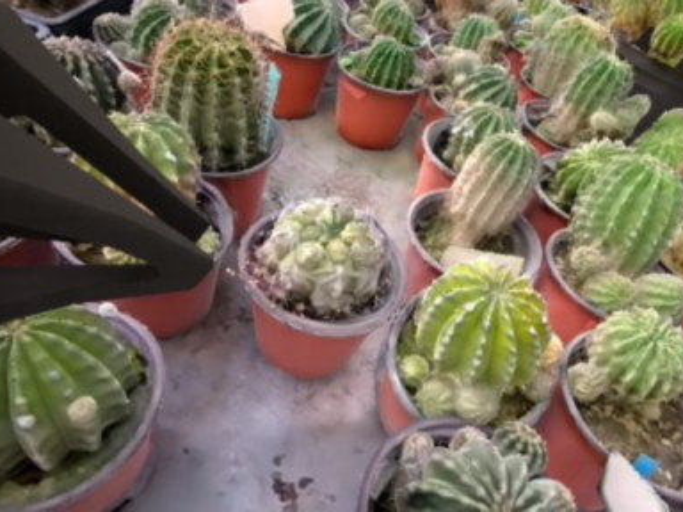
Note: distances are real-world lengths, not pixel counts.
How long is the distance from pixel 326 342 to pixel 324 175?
0.27 metres

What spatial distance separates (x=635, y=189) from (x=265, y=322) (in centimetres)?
29.3

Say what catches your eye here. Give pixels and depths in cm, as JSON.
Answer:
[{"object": "potted cactus", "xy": [297, 240], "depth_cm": 30.4}]

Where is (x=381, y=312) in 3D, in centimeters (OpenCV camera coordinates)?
(2.8, 3.8, 32.3)

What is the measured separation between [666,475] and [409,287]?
0.22 metres

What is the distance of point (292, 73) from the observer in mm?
545

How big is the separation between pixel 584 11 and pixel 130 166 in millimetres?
927

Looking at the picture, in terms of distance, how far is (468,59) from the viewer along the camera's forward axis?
51.5cm

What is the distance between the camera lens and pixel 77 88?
0.403 feet

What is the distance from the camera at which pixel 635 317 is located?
0.30 m

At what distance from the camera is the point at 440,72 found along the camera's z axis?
54.2 cm

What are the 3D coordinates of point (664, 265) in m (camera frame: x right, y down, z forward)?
(0.298, 0.009, 0.430)

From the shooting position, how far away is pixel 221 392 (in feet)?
1.16

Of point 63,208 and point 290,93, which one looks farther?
point 290,93

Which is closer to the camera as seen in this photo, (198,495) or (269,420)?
(198,495)

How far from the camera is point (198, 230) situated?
15.7 centimetres

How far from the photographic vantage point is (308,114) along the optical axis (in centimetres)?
61.2

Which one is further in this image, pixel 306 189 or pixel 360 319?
pixel 306 189
